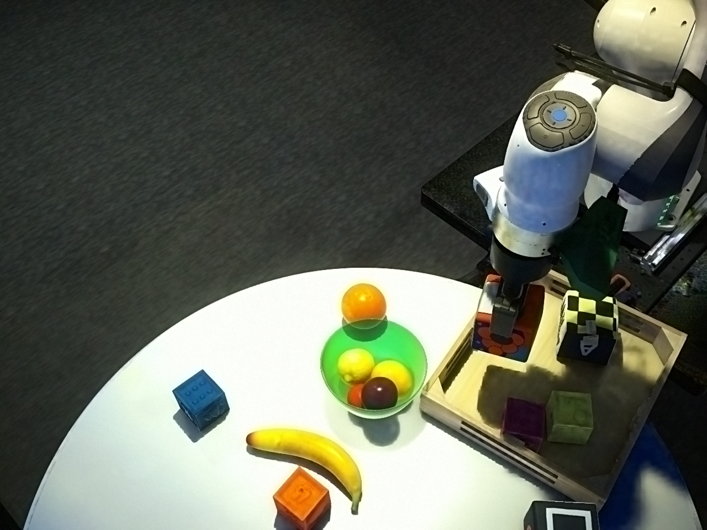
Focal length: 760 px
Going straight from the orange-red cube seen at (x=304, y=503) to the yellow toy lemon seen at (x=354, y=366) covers 20.8 centimetres.
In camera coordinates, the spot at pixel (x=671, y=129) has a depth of 75.7 centimetres.
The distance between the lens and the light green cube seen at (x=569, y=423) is 104.1 centimetres.
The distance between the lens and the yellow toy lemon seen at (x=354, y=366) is 109.8 centimetres.
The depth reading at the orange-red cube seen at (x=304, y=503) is 99.0 centimetres.
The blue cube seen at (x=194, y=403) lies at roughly 108.0 centimetres from the camera.
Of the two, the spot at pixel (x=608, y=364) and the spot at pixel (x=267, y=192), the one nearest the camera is the spot at pixel (x=608, y=364).
